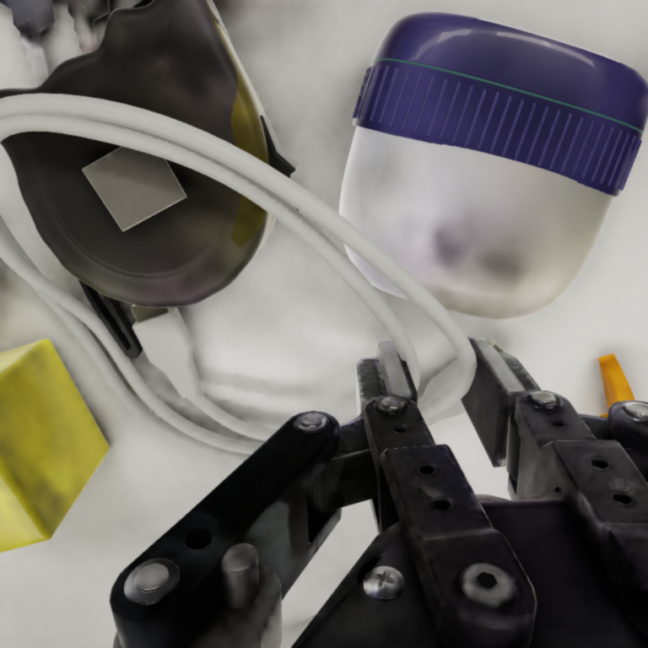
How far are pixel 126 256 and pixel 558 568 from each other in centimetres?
12.4

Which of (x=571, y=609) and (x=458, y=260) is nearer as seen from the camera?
(x=571, y=609)

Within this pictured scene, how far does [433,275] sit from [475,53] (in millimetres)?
51

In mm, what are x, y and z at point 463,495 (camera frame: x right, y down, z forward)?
(22, 27, 85)

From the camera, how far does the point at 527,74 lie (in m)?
0.120

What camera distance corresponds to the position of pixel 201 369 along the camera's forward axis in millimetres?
196

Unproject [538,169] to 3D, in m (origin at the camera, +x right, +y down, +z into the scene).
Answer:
(0.051, -0.037, 0.127)

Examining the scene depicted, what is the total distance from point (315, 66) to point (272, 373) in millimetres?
103

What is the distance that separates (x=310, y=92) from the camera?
0.532ft

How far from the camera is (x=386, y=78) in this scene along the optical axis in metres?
0.127

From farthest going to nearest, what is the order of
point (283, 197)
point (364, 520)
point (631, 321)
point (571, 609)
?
point (364, 520), point (631, 321), point (283, 197), point (571, 609)

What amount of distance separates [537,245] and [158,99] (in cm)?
10.0

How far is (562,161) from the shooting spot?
12.7 centimetres

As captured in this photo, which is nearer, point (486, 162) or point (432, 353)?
point (486, 162)

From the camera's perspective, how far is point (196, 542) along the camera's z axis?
88mm

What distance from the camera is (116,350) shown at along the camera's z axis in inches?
7.35

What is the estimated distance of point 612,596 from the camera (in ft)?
0.243

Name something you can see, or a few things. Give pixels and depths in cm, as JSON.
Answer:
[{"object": "coiled white cable", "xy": [31, 116], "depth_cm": 11.9}]
